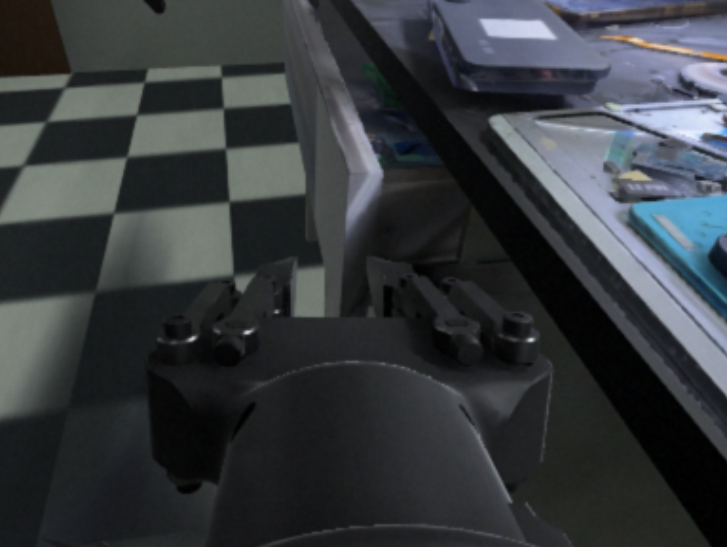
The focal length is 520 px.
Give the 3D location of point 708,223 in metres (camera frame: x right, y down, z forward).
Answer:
(0.123, -0.019, 0.201)

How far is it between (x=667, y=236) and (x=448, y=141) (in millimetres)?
121

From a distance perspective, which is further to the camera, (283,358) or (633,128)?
(633,128)

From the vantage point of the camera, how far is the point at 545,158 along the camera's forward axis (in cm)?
23.8

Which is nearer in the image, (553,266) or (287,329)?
(287,329)

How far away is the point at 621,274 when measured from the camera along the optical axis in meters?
0.186

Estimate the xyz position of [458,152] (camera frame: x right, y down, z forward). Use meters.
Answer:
(0.048, -0.063, 0.272)

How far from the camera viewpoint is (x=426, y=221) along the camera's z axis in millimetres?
329

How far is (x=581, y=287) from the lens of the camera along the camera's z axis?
19.0 centimetres

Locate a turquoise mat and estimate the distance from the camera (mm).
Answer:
[678,236], 195 mm

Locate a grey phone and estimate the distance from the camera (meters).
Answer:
[519,42], 0.301 meters

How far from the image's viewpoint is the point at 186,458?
112 mm

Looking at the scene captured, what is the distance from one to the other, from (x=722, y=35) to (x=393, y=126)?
275 millimetres

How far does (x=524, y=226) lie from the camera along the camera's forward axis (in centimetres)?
22.0

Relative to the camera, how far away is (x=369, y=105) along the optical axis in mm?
582

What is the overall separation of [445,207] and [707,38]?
247 mm

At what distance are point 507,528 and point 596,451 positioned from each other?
0.563 meters

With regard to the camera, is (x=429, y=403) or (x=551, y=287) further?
(x=551, y=287)

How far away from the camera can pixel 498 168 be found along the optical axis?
24.4cm
